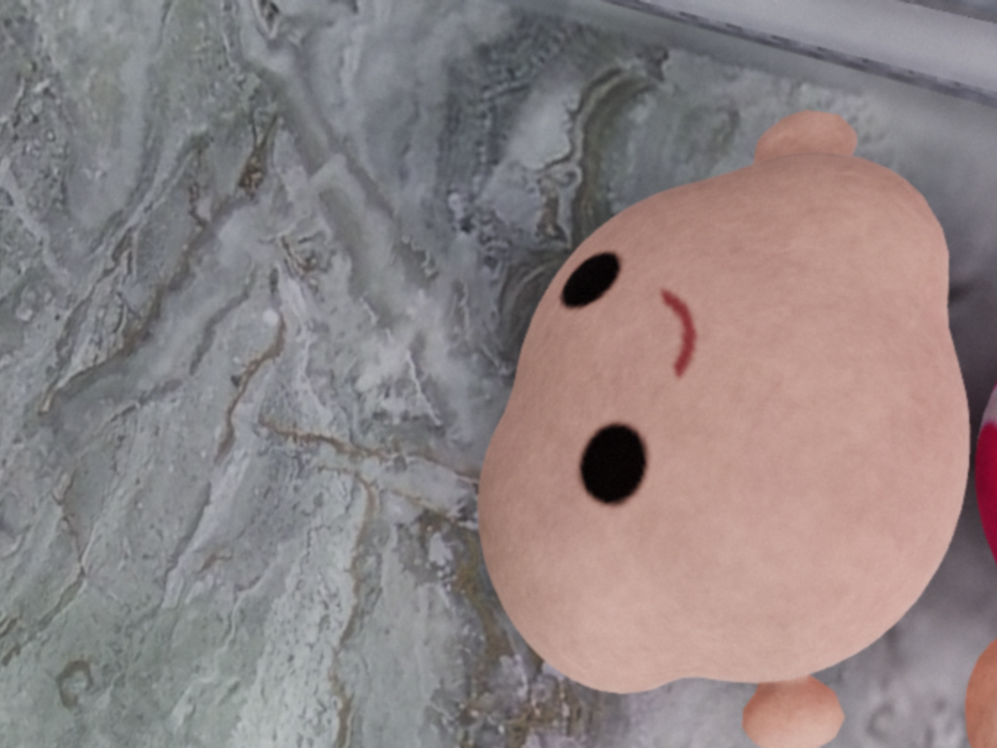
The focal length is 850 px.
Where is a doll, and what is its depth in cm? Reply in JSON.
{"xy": [692, 422], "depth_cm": 13.1}
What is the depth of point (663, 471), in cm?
13.3
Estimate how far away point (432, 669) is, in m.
0.23
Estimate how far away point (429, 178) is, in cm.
24.3
